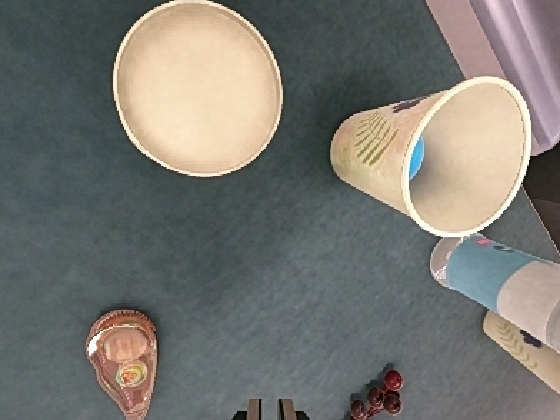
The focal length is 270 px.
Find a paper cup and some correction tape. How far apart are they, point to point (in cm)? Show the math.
Paper cup: at (216, 63), depth ~ 9.0 cm
Correction tape: at (119, 335), depth ~ 17.1 cm
Gap across the image ~ 15.0 cm
Depth gap = 17.1 - 9.0 = 8.1 cm
Straight-line distance = sqrt(gap across the image**2 + depth gap**2) = sqrt(15.0**2 + 8.1**2) = 17.0 cm
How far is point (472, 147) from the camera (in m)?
0.16
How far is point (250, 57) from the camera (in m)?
0.09
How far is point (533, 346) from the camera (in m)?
0.26
